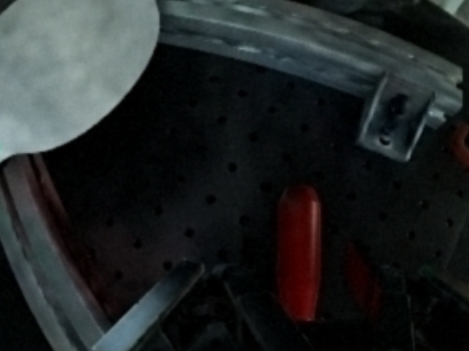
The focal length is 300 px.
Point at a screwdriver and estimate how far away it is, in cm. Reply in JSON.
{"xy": [299, 232], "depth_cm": 16.4}
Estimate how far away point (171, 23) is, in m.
0.187
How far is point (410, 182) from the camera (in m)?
0.200
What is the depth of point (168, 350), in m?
0.074
